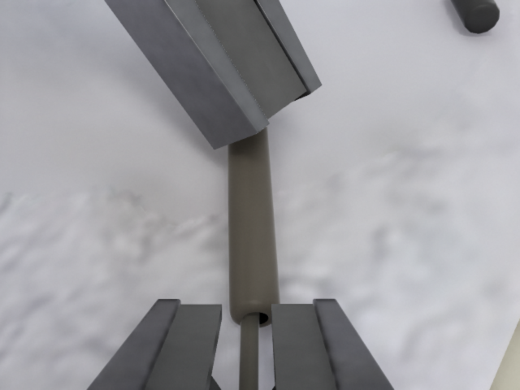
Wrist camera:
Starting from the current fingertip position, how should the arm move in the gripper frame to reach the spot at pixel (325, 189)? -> right 1.8 cm; up 2.5 cm; forward 4.4 cm
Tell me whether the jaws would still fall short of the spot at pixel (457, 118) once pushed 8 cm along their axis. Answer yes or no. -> no
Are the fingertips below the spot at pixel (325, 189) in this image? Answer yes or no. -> yes
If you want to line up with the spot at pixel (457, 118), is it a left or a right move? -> right
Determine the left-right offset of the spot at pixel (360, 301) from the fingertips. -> right 2.4 cm
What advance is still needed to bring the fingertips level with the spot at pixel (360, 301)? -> 2.1 cm
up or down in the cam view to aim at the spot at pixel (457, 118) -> up
